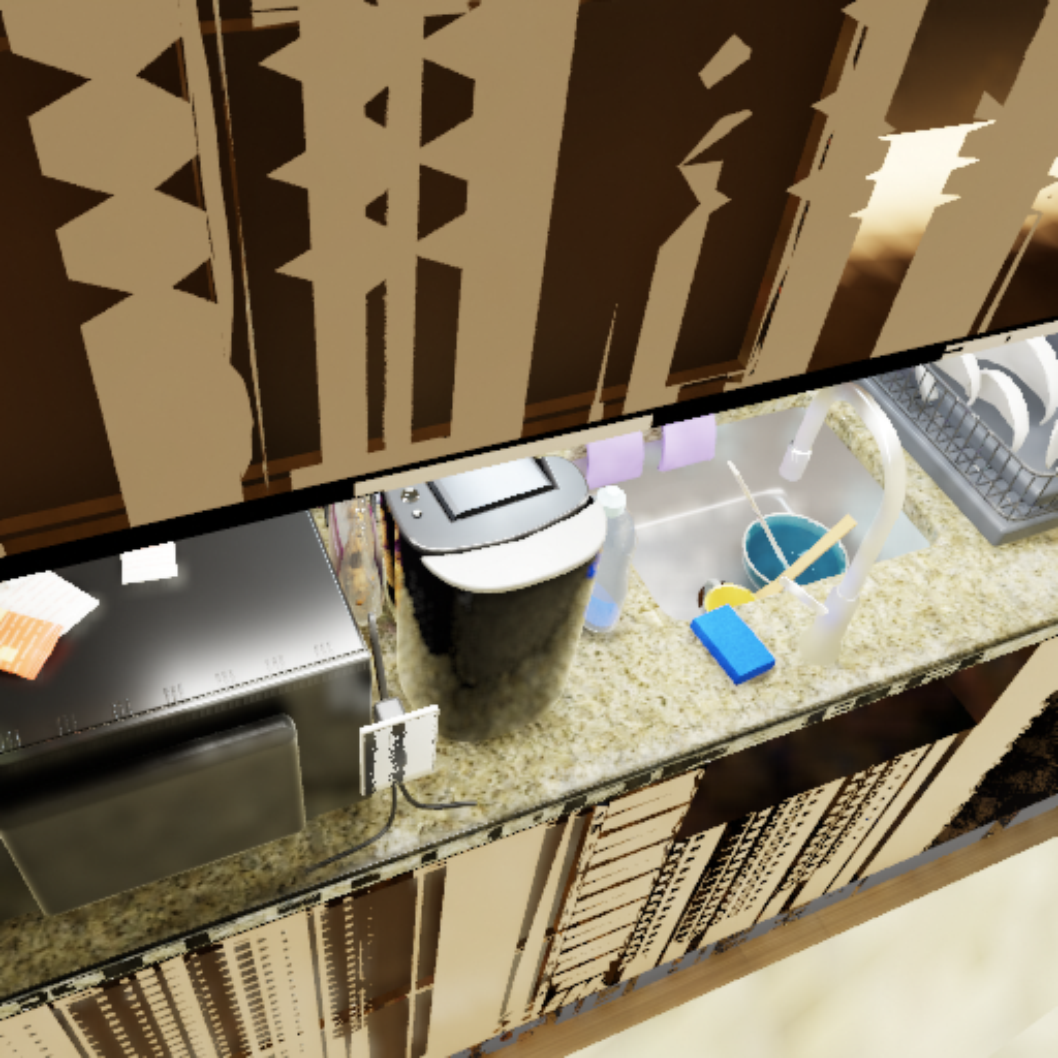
length of the blue sponge seen at column 726, row 649 (centimetres): 10.5
the blue sponge seen at column 726, row 649 observed depth (centimetres): 138.4
